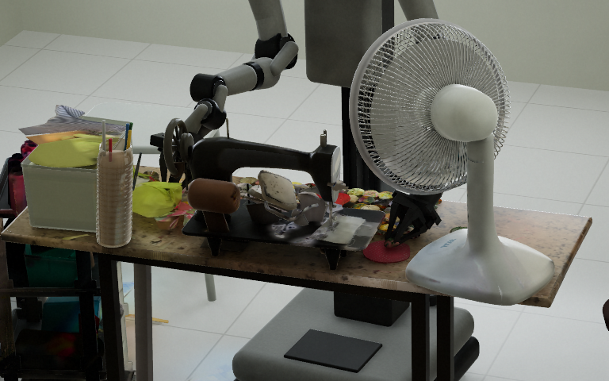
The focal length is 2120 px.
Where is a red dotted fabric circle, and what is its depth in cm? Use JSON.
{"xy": [377, 253], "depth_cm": 432.7}
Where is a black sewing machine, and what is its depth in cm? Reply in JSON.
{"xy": [220, 218], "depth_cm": 428.5}
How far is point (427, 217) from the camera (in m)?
4.37
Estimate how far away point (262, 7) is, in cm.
482.1
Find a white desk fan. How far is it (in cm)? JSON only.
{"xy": [465, 127], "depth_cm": 403.6}
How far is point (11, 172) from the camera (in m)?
4.92
